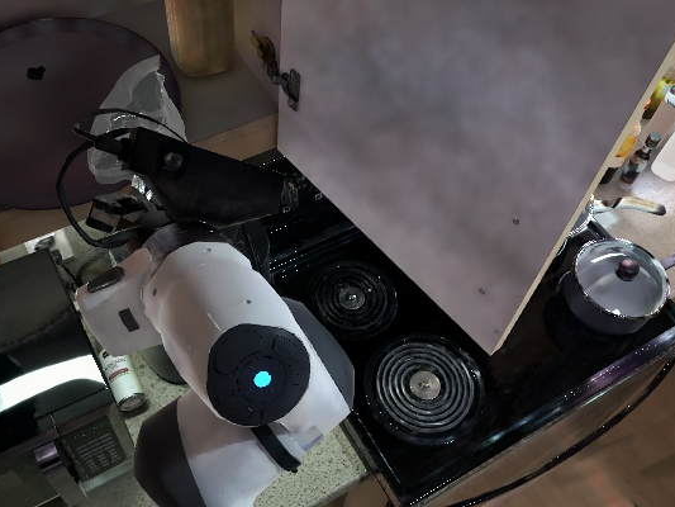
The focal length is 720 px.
the container @ (666, 112) z distance from camera = 5.9 ft
the surface at (490, 53) depth = 2.0 ft
the grey pot @ (603, 320) camera distance = 4.7 ft
nearer of the surface at (364, 268) and the surface at (76, 450) = The surface at (76, 450)
the surface at (571, 0) range from camera = 1.7 ft
range the surface at (48, 398) to the container @ (666, 112) = 5.1 ft
